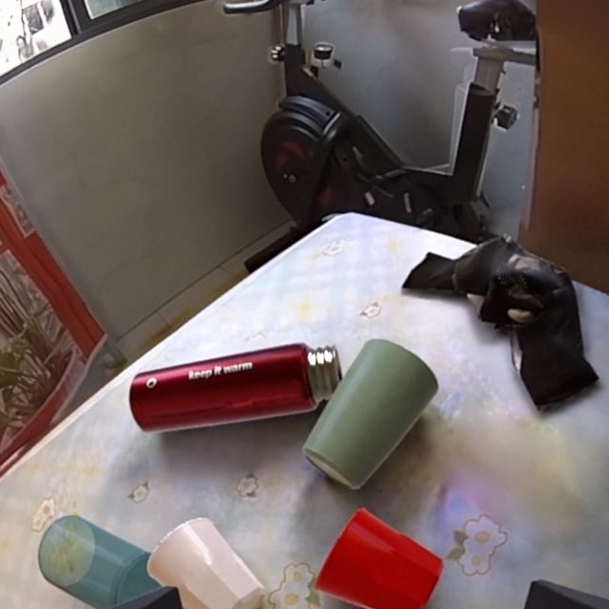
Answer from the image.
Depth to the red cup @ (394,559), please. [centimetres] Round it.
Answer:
19 centimetres
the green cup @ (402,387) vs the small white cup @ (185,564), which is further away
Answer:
the green cup
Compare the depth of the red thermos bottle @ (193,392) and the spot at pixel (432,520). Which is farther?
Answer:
the red thermos bottle @ (193,392)
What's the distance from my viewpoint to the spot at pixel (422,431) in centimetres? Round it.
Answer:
31 centimetres
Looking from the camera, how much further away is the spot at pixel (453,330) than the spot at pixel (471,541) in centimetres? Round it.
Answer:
16 centimetres
